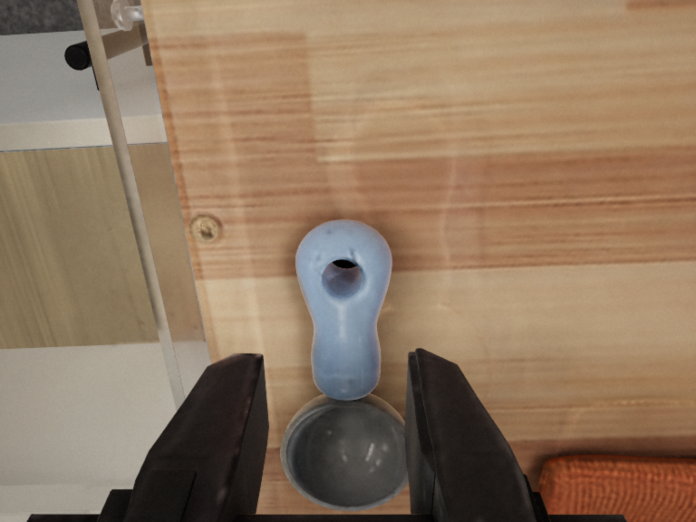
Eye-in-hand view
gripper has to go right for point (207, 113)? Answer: no
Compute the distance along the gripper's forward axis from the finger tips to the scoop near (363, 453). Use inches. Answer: Roughly 1.0 in ahead of the tips.
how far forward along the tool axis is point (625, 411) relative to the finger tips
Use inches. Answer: 1.1 in or so.
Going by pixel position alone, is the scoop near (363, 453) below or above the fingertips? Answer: The scoop near (363, 453) appears below the fingertips in the image.
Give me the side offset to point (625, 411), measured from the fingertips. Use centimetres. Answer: Looks like 8.5 cm to the right.
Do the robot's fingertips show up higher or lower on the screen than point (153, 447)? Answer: In the picture, the robot's fingertips appear higher than point (153, 447).
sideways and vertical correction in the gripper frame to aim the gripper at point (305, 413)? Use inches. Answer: It's 0.3 in to the left and 0.7 in down.
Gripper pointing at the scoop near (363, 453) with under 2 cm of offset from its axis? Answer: no
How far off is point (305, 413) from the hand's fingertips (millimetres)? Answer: 25 mm away.
